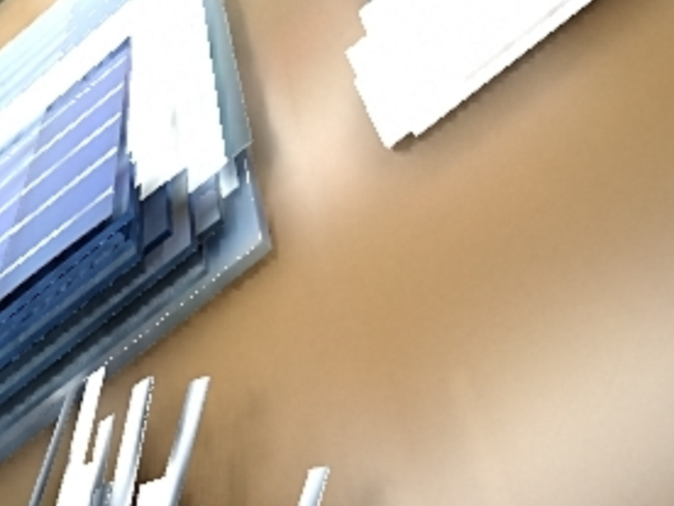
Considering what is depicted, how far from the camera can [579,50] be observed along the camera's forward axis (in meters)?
0.158

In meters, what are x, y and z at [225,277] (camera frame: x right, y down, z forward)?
(-0.022, 0.004, 0.181)

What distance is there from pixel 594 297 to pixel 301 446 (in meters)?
0.049

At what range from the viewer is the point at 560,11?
0.163 m

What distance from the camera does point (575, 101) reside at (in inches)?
5.90

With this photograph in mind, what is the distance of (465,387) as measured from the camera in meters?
0.128

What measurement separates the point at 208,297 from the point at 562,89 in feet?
0.256

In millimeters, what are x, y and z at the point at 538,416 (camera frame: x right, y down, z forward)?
(25, 20, 117)

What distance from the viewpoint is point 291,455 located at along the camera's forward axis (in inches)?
5.59

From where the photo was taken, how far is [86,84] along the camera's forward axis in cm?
25.2

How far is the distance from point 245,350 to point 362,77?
0.056 meters

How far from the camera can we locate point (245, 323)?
0.172 m

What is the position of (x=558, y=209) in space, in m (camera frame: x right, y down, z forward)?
(0.033, -0.007, 0.137)

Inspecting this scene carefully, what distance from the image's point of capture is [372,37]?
185 millimetres

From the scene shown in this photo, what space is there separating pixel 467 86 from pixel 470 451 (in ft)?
0.239

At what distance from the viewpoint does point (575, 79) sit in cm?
15.4
